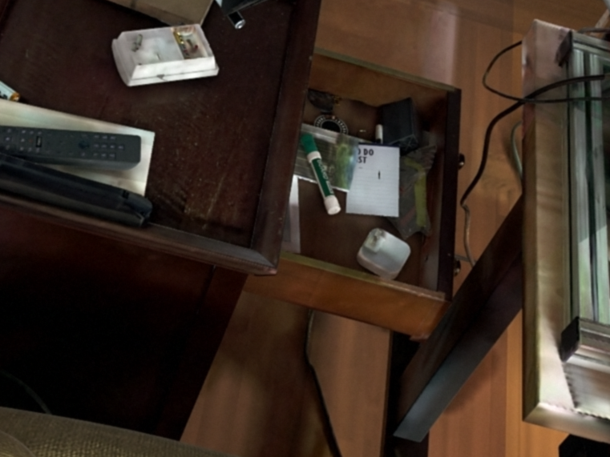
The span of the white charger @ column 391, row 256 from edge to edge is six centimetres.
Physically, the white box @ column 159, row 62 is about twelve centimetres in length.
